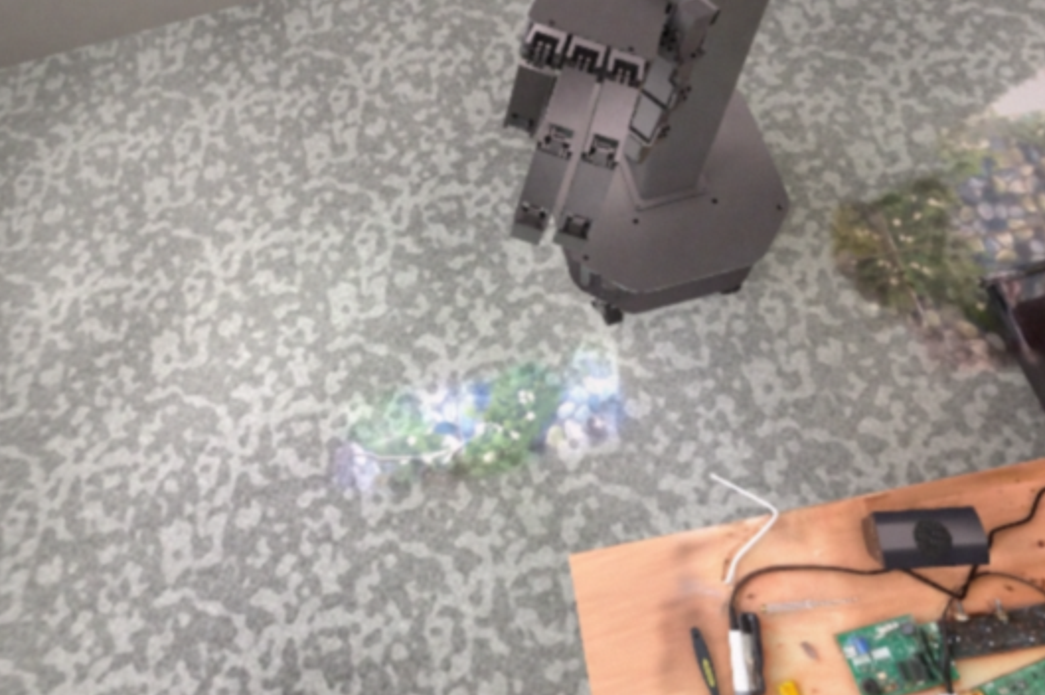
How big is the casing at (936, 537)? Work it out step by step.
Actual size ≈ 13.9 cm
Edges: (875, 541), (985, 534)
Apparent size = sqrt((985 - 875)^2 + (541 - 534)^2) = 110 px
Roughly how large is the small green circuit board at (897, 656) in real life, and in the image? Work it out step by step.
Actual size ≈ 12.2 cm
Edges: (851, 669), (942, 644)
Apparent size = sqrt((942 - 851)^2 + (669 - 644)^2) = 94 px
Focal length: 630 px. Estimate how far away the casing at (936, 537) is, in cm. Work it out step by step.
Depth = focal length * actual size / apparent size = 630 * 13.9 / 110 = 79.6 cm
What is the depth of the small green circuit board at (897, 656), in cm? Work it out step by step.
Depth = focal length * actual size / apparent size = 630 * 12.2 / 94 = 81.8 cm
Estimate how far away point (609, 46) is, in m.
0.44
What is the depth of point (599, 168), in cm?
42.3
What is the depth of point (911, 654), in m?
0.82
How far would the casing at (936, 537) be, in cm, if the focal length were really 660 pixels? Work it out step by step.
Depth = focal length * actual size / apparent size = 660 * 13.9 / 110 = 83.4 cm
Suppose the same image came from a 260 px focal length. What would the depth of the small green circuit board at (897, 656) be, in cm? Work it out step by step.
Depth = focal length * actual size / apparent size = 260 * 12.2 / 94 = 33.7 cm
